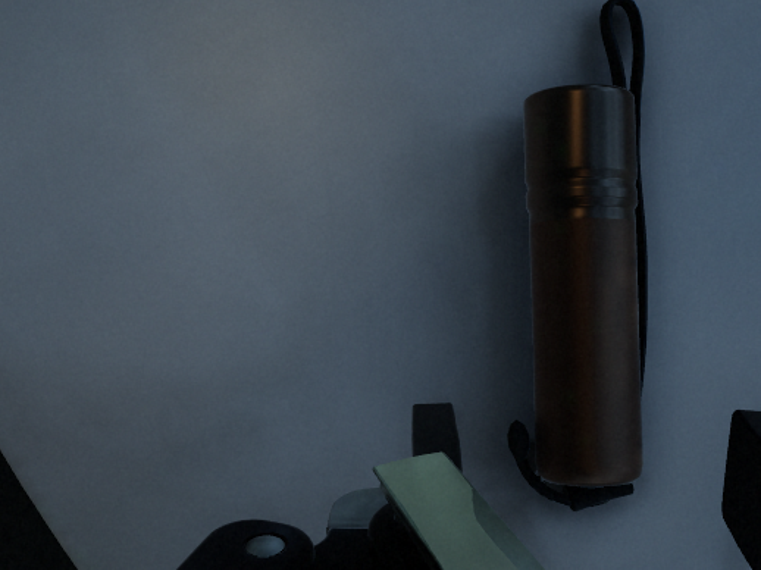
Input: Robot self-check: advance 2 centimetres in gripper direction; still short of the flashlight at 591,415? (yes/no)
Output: yes
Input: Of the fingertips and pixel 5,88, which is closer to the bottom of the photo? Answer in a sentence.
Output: The fingertips are closer to the bottom edge than pixel 5,88.
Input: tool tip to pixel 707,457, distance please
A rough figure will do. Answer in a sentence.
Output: Measured at the fingertips, my distance to pixel 707,457 is 8 centimetres.
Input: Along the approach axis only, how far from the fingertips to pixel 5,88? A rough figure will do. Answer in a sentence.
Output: Pixel 5,88 lies ahead of the gripper tips, along the gripper axis, by 9 centimetres.
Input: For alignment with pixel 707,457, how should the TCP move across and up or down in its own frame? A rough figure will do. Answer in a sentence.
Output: The alignment correction needed for pixel 707,457 in the gripper's own frame is 4 centimetres to the right and 3 centimetres down.
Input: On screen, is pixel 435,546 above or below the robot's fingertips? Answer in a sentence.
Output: In the photo, pixel 435,546 is below the robot's fingertips.
